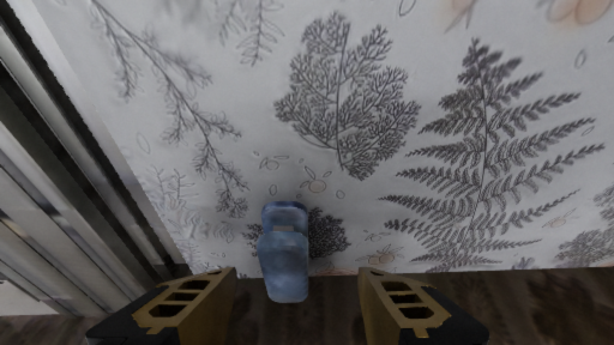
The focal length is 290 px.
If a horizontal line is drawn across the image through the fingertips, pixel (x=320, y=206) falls above it.
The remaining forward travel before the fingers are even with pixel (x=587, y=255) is 4 centimetres.
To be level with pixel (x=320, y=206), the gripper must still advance 2 centimetres.
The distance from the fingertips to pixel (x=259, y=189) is 5 centimetres.
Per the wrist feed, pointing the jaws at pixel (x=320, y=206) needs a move up.
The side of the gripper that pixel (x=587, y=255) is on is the right.
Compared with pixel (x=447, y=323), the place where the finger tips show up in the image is higher.
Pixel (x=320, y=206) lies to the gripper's right.
